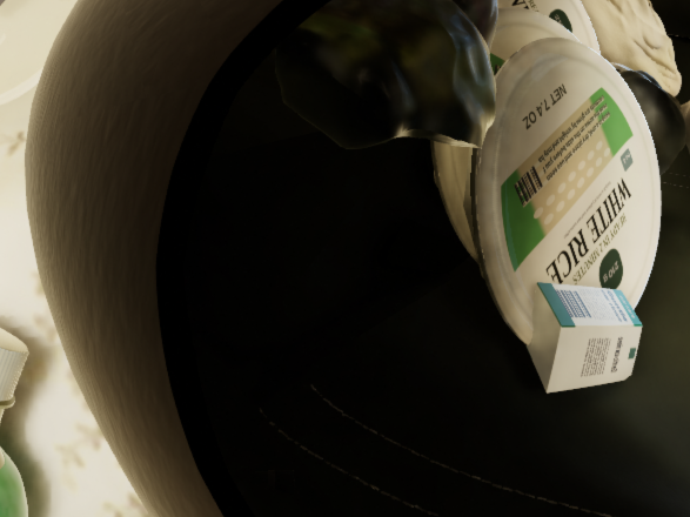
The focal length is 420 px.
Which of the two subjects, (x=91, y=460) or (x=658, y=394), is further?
(x=658, y=394)

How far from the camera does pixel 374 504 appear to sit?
0.293ft

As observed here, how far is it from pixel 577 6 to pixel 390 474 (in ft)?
0.931

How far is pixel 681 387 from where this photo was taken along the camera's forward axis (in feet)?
0.497

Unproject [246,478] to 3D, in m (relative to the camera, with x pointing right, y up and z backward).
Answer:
(-0.022, -0.053, -0.089)

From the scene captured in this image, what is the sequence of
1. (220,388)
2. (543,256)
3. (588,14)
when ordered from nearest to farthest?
(220,388), (543,256), (588,14)

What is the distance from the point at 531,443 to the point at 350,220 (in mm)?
120

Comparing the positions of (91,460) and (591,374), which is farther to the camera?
(591,374)

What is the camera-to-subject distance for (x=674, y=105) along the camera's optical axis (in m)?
0.181

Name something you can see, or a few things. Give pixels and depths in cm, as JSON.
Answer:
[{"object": "white carton", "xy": [578, 329], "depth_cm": 14.3}, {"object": "rice bowl", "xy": [542, 186], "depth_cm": 15.2}]

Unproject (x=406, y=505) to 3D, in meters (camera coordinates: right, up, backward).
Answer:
(0.018, -0.060, -0.090)

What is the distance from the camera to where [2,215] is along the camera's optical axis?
118mm

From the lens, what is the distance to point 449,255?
0.190 metres

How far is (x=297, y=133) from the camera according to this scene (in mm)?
190

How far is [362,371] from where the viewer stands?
14.5 cm

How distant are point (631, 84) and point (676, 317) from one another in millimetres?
126

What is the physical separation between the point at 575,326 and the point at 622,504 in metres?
0.069

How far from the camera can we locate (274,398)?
13.1cm
